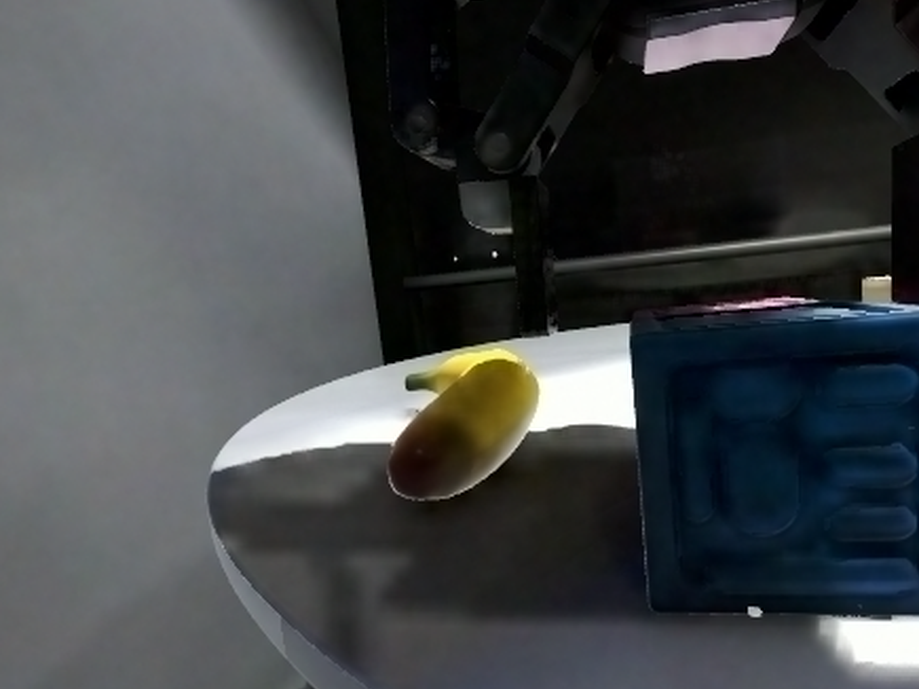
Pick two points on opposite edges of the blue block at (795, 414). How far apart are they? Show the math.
True span ≈ 6.0 cm
Opposite edges: (795, 304), (795, 615)
Span in the image = 615 − 304 = 311 px
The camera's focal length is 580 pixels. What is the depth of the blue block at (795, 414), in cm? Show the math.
Depth = focal length × true span ÷ span in the image = 580 × 6.0 ÷ 311 = 11.2 cm
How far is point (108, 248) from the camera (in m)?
0.605
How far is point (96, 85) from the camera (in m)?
0.605
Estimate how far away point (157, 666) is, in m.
0.622
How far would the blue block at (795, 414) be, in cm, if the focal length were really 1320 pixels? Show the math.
Depth = focal length × true span ÷ span in the image = 1320 × 6.0 ÷ 311 = 25.5 cm
